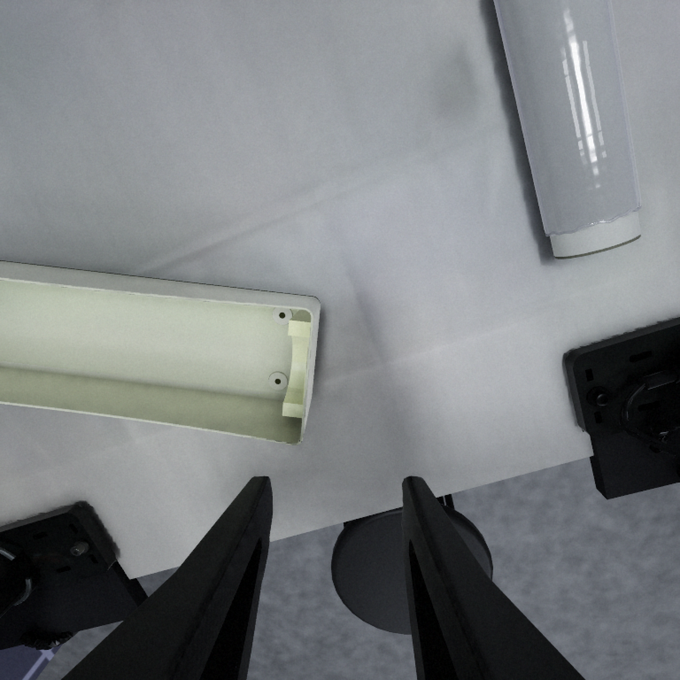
Which one is deeper in the image, the long cream open box at column 63, row 362 or the long white tube at column 576, row 99?
The long cream open box

Which one is deeper in the image, point column 489, row 136 or point column 214, row 537?
Point column 489, row 136

Which one is deeper in the image, point column 411, row 144 or point column 3, row 422?
Point column 3, row 422

Camera-to-point column 421, row 216 range (centimetres)?
23.2 cm

